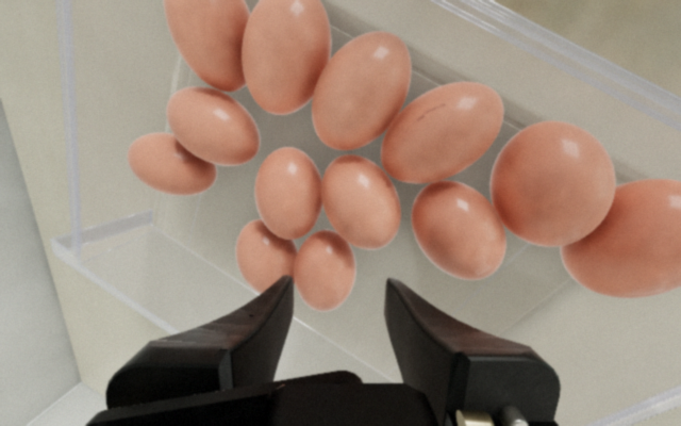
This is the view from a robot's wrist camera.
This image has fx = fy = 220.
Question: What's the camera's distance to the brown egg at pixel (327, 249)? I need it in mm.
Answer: 135

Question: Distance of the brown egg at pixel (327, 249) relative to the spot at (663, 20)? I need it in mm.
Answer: 184

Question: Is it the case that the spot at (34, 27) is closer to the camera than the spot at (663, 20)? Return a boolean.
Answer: false

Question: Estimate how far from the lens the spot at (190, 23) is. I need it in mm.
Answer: 103

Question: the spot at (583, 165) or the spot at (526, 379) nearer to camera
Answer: spot at (526, 379)

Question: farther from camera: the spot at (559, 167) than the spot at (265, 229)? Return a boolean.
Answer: false

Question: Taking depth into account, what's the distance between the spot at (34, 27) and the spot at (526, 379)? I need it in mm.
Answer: 380

